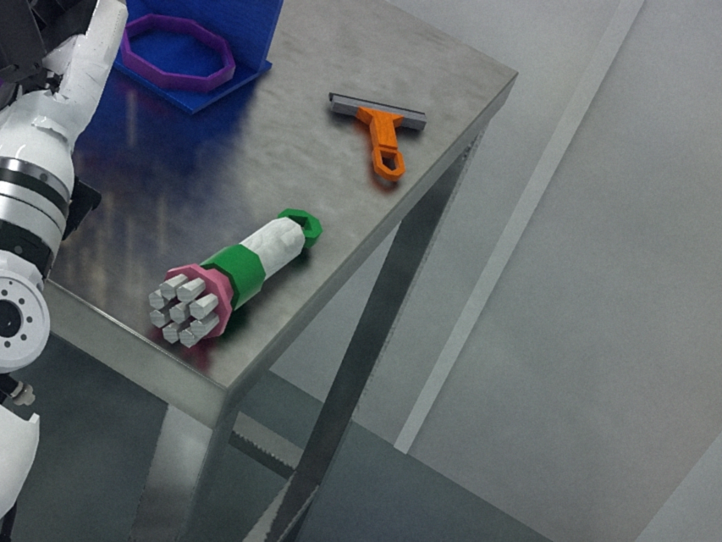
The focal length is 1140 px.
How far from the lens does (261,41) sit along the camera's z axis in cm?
88.7

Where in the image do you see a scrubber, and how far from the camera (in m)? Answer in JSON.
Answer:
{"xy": [256, 250], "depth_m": 0.701}

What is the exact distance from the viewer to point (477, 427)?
1.604 metres

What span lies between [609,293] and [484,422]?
0.296 meters

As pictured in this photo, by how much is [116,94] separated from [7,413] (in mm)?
351

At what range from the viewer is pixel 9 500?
0.521 m

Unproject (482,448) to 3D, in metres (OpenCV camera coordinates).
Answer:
(0.174, 0.253, 1.619)

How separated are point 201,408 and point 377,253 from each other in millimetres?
878

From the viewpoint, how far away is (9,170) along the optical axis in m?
0.594

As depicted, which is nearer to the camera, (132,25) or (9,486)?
(9,486)

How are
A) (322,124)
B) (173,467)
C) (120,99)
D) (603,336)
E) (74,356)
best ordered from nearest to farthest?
(173,467) < (120,99) < (322,124) < (603,336) < (74,356)

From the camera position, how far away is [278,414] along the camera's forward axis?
1667 millimetres

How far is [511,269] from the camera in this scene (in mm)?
1450

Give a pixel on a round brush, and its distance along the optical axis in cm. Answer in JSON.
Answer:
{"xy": [204, 291], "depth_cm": 65.2}

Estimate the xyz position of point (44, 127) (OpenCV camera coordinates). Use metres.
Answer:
(-0.171, -0.078, 0.618)

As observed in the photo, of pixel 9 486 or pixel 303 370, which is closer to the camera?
pixel 9 486

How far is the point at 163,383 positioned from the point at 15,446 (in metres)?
0.146

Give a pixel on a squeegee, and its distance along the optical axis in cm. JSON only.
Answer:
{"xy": [367, 111], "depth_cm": 89.8}

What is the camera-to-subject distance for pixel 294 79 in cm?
92.2

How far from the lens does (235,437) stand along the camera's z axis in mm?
1397
